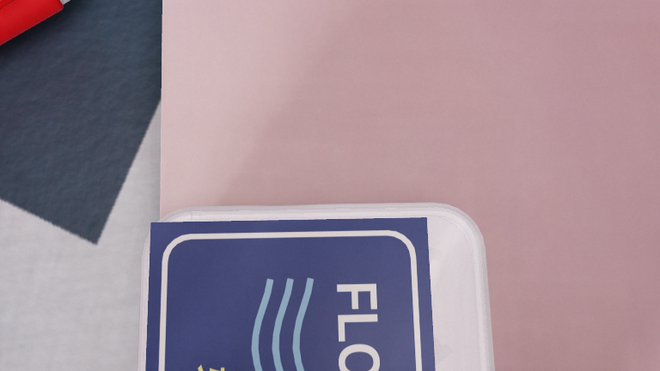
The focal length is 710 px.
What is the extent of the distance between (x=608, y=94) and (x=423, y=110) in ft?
0.113

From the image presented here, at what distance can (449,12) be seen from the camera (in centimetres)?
13.4

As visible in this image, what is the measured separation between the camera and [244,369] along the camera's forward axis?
9.6 cm

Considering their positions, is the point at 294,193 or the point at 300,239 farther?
the point at 294,193

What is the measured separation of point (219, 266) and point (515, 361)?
0.054 meters

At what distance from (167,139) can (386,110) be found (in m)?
0.040

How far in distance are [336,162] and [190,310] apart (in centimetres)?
4.1

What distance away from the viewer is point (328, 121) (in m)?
0.128

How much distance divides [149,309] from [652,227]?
8.7cm

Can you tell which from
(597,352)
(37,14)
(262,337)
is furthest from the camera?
(37,14)

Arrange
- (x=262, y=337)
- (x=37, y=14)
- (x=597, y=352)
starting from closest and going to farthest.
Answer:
1. (x=262, y=337)
2. (x=597, y=352)
3. (x=37, y=14)

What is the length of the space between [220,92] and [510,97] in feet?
0.174

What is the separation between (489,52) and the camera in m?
0.132

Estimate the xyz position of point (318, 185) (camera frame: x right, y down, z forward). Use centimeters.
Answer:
(-0.2, 0.0, 12.6)

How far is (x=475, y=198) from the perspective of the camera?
0.413ft

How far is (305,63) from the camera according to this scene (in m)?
0.131

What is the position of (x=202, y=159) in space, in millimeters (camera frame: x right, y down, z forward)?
(-23, -5, 126)

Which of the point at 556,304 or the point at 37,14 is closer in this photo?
the point at 556,304

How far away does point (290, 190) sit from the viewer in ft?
0.411

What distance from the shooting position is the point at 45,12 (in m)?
0.152

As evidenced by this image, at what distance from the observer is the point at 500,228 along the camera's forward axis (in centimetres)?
12.5

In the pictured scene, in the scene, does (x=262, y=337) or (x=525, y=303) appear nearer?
(x=262, y=337)

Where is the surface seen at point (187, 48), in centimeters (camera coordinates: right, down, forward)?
(-2.6, -2.5, 13.1)
